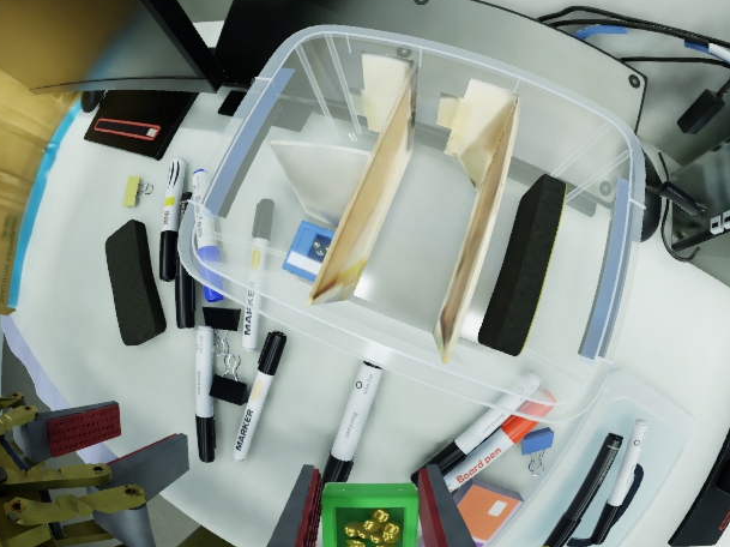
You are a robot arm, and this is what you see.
How should I move — left/right, up/down — so the gripper aims at the dividers located at <363, 196> in mm?
=> left by 3, up by 133
Which direction along each gripper axis, and how far, to get the fingertips on the black eraser located at <537, 244> in mm?
=> right by 111, up by 108, forward by 77
i need the depth for the dividers located at <363, 196>
[mm] Leave out the unit.
=> 172
